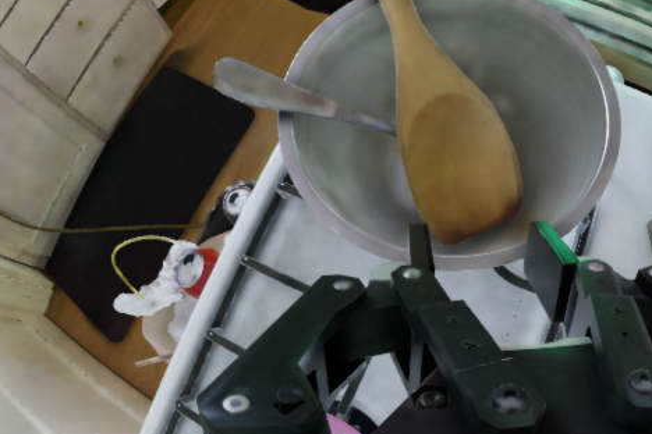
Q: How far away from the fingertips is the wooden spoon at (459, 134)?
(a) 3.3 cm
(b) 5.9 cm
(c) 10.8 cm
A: c
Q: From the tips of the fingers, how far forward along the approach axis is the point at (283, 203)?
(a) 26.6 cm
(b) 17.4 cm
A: b
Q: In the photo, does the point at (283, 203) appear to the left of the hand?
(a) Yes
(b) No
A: a
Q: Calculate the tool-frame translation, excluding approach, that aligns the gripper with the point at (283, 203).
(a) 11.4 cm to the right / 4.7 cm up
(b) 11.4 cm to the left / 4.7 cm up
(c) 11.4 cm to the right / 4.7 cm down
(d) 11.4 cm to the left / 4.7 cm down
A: d
